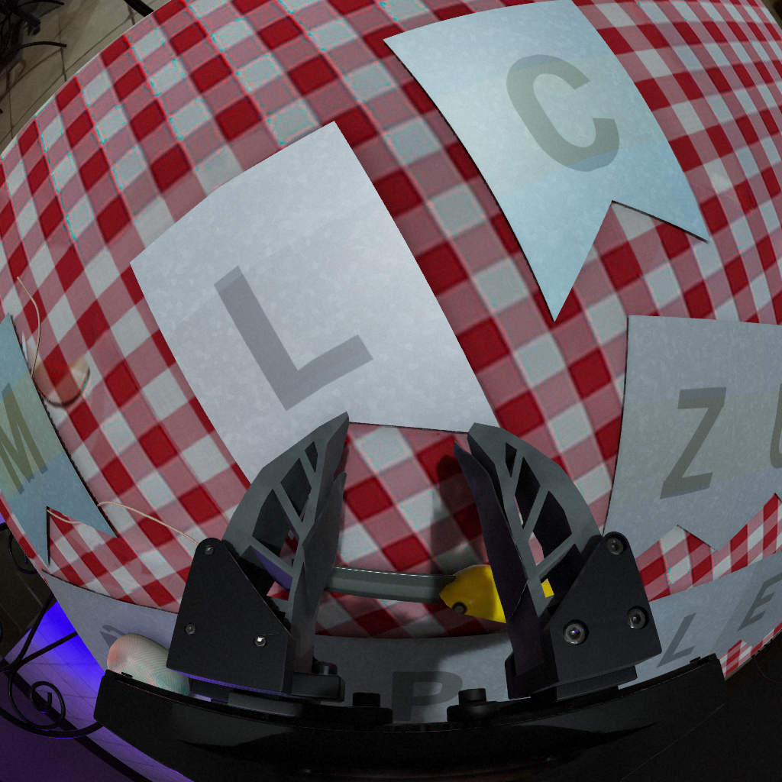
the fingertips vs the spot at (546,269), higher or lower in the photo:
lower
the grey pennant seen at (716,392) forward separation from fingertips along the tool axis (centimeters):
3.2
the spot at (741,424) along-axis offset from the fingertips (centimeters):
2.2
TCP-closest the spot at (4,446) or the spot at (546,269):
spot at (546,269)
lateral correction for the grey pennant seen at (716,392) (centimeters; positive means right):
17.8
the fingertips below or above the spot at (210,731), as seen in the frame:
above
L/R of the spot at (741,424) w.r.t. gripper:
right
